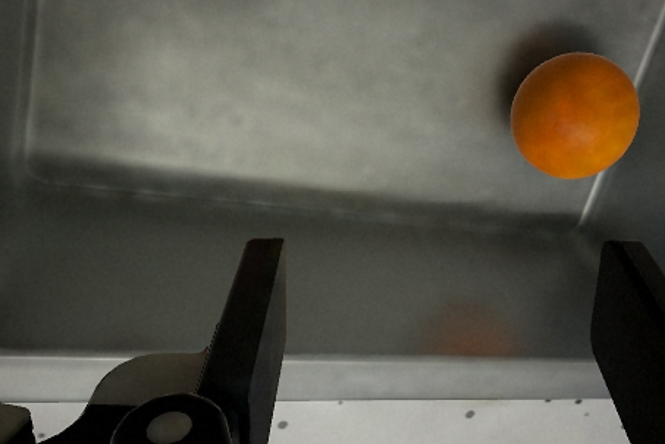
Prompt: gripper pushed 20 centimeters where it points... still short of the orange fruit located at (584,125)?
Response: no

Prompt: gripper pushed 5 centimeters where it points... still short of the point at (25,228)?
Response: yes

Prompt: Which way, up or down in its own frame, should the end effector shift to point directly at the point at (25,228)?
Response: down

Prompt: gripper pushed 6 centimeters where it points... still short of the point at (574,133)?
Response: yes

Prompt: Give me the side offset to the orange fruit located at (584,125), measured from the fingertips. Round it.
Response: 5 centimeters to the right

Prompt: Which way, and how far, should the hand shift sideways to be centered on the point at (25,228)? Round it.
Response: 11 centimeters to the left

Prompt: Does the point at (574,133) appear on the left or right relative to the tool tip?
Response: right

